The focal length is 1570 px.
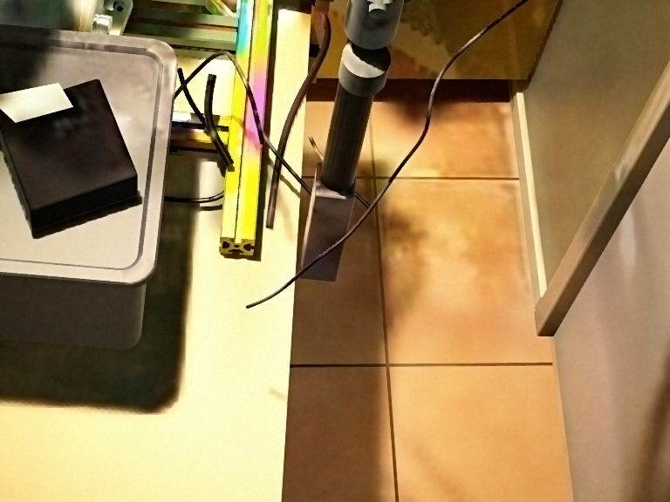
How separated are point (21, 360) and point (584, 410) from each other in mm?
1077

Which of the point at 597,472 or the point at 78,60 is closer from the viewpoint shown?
the point at 78,60

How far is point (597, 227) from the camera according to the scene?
2.333 meters

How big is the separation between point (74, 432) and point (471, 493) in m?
1.011

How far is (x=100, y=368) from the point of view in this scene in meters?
1.744

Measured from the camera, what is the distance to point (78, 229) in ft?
5.262

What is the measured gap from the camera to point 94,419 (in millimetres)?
1716

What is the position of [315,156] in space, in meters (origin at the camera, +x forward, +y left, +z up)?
(2.804, 0.035, 0.169)

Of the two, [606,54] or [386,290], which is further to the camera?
[386,290]

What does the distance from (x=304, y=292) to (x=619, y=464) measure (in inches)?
25.35

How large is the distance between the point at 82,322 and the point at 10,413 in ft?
0.422

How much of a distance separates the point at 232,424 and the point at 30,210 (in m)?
0.343

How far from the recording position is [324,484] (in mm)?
2540

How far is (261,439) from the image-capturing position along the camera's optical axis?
172.6 centimetres

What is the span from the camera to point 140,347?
1.761 metres

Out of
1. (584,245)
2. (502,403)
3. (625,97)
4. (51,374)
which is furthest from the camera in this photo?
(502,403)

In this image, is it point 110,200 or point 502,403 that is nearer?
point 110,200

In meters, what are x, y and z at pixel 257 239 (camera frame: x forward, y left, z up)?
(1.840, 0.090, 0.014)

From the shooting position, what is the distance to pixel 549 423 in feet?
8.624

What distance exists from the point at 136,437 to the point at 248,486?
133 mm

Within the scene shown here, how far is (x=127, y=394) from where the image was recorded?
5.688ft

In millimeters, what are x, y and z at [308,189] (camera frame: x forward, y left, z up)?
(1828, 31, 71)

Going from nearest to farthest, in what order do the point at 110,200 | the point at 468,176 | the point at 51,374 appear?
the point at 110,200 → the point at 51,374 → the point at 468,176
